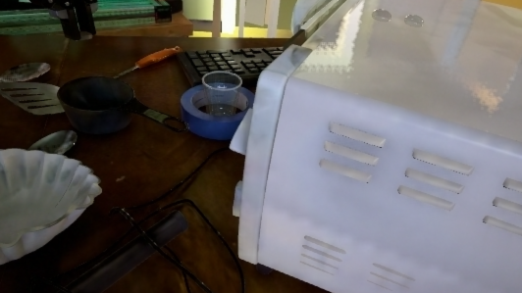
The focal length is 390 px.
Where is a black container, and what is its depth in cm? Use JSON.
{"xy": [91, 95], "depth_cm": 52.1}
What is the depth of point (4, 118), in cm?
48.6
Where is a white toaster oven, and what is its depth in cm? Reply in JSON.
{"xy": [504, 191], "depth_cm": 21.9}
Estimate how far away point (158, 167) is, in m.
0.45
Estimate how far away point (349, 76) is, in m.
0.25
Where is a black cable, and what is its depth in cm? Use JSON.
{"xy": [242, 280], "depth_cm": 31.6}
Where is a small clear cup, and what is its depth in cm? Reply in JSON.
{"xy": [221, 96], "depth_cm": 50.0}
